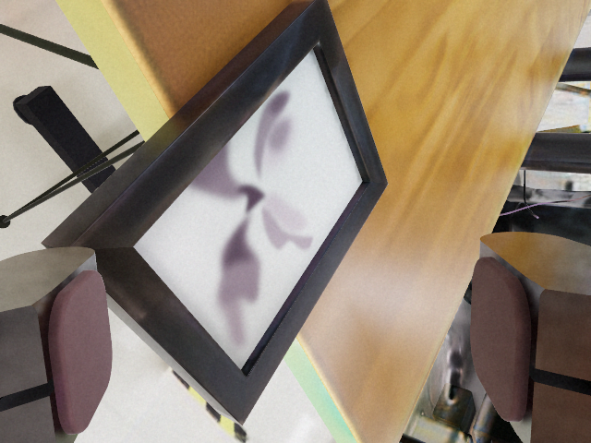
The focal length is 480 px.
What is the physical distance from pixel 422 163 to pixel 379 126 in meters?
0.072

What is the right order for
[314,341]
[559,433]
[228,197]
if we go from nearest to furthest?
[559,433] < [228,197] < [314,341]

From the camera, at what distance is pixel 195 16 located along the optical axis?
17.9 centimetres

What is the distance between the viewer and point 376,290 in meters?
0.324

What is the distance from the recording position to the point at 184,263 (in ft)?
0.581

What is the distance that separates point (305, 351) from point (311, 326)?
14 mm

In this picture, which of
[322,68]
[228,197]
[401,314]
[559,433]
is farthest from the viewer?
[401,314]

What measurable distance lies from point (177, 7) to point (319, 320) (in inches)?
6.90

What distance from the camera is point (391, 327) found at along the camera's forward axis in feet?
1.148

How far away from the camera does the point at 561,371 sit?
0.084 m

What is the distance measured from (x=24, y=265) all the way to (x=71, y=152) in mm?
760

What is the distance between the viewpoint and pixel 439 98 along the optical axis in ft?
1.196

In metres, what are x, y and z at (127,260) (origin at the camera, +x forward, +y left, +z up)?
(0.153, 0.053, -0.012)

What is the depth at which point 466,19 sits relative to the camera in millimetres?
388

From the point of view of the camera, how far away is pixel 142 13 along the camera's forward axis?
0.162 meters

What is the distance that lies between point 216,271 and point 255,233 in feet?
0.083

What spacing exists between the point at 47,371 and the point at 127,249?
0.067m

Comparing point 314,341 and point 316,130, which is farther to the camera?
point 314,341

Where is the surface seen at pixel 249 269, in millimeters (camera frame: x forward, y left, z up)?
(206, 20, -20)

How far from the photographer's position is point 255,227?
205mm

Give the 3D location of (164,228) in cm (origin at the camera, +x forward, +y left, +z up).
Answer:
(16.8, 4.6, -0.2)

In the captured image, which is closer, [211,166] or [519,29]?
[211,166]

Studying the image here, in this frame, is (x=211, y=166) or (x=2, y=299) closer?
(x=2, y=299)
